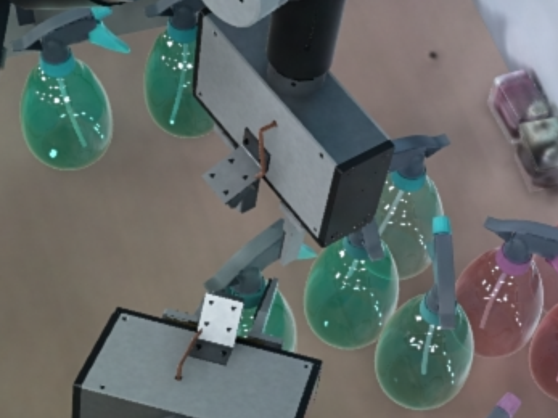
> How wide do my fingers need to spread to hold the green spray bottle at pixel (60,139)?
Something like 0.082 meters.
> If I'm looking through this camera, how far away is the pink spray bottle at pixel (484,286)?
The pink spray bottle at pixel (484,286) sits about 1.142 meters away.
